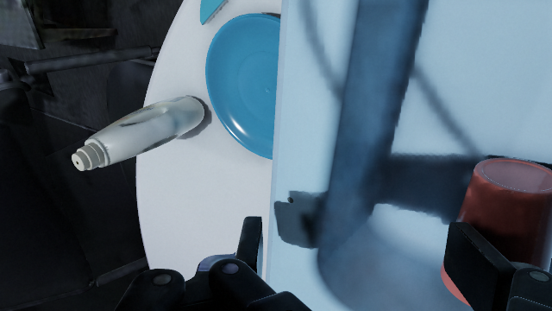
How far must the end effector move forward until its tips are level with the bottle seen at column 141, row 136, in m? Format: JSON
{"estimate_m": 0.106}
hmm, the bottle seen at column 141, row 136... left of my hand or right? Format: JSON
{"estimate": "left"}
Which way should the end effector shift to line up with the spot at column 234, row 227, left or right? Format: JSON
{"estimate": "left"}
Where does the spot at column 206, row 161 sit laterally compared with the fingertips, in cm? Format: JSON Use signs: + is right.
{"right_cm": -9.4}
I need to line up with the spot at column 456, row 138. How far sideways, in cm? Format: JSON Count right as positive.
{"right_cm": 4.7}
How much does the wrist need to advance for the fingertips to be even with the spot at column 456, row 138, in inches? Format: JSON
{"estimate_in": 0.7}
